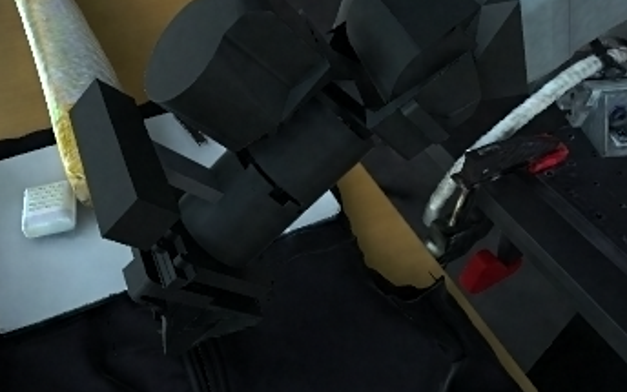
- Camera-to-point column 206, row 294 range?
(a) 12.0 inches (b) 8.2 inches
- a
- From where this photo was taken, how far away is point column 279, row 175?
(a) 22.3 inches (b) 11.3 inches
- b
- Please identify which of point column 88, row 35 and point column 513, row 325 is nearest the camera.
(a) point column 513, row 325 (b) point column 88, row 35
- b
